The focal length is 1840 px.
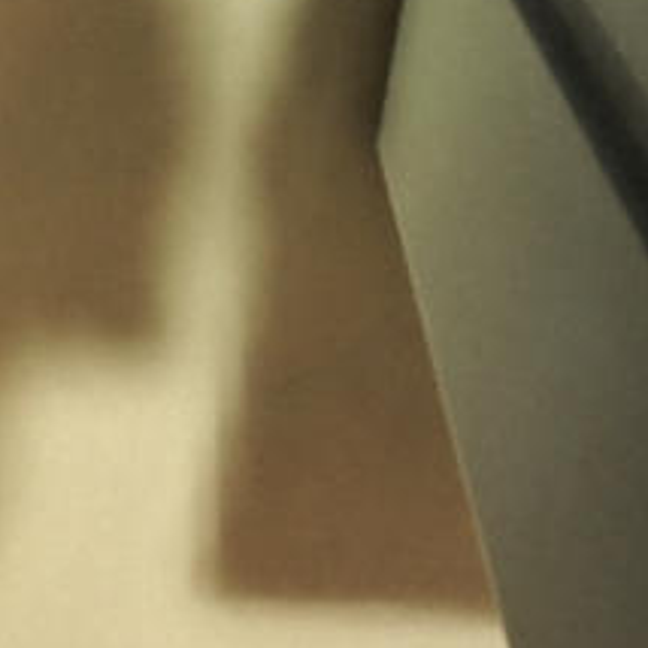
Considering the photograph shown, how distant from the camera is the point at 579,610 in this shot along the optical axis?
291 millimetres

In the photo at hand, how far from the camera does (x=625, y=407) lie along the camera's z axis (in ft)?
0.914

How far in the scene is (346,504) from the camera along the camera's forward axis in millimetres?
566

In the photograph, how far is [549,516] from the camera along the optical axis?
0.312 m

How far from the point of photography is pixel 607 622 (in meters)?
0.278

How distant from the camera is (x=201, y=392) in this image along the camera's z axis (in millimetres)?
538

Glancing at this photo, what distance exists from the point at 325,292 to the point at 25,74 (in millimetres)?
107

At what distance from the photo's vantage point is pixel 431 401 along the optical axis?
1.806 feet

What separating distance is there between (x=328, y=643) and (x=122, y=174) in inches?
7.08

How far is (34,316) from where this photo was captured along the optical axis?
518 mm

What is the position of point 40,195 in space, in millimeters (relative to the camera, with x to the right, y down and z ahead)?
(-77, -35, 500)

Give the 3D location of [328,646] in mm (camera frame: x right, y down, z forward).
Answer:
(1, 104, 593)

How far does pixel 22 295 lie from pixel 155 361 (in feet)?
0.145

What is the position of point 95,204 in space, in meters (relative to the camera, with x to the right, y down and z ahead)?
(-0.063, -0.033, 0.503)

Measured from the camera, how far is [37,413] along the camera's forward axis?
53.5 centimetres
